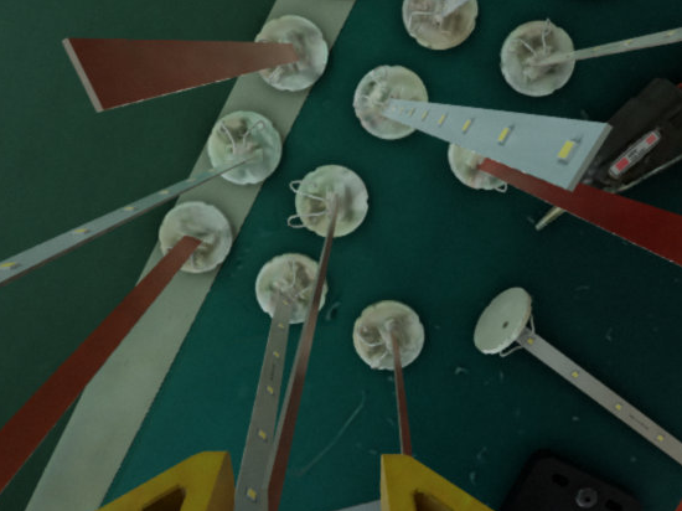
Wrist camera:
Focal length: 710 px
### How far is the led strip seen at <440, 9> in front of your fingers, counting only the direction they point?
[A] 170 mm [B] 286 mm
B

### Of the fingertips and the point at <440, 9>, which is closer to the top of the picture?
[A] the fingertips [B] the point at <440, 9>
B

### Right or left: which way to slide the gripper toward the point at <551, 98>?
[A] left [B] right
B

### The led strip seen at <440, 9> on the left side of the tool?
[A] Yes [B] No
B

